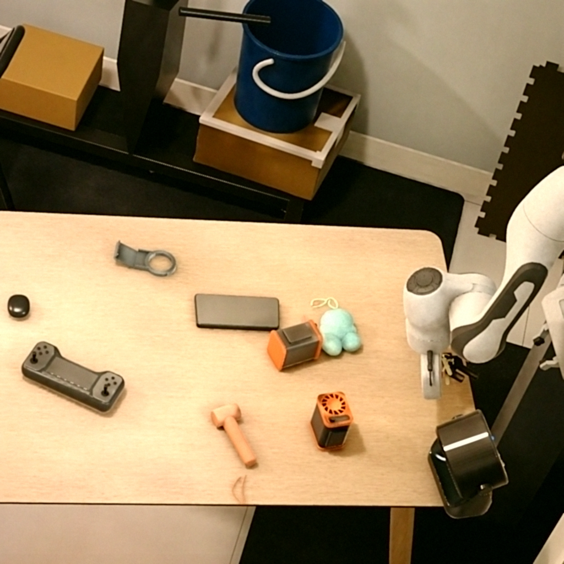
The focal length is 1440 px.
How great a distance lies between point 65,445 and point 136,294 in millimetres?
398

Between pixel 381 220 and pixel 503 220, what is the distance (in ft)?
1.181

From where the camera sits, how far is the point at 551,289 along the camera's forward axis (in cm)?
420.8

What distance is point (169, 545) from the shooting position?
3.471 m

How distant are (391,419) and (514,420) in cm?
55.0

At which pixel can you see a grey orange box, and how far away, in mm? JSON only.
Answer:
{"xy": [297, 339], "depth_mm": 2865}

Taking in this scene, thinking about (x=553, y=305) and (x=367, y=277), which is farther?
(x=367, y=277)

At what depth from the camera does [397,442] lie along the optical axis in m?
2.844

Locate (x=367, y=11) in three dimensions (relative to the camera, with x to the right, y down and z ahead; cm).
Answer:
(23.9, -75.5, 400.5)

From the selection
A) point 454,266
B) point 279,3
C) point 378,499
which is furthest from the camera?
point 454,266

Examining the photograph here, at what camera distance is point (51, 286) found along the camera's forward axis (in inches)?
116.01

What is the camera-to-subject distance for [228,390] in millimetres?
2855

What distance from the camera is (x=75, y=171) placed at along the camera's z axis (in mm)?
4184

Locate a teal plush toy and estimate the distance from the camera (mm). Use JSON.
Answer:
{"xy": [337, 322], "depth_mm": 2956}

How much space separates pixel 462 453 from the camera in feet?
8.695

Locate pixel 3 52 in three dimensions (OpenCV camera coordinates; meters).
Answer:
(-0.608, -0.501, 3.135)

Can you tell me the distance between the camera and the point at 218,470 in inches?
107.63

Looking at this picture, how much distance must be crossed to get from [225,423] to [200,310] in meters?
0.283

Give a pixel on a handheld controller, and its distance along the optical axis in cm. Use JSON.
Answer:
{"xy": [50, 367], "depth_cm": 277.1}

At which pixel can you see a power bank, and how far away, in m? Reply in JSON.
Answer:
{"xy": [234, 308], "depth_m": 2.968}

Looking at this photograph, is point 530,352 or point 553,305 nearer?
point 553,305
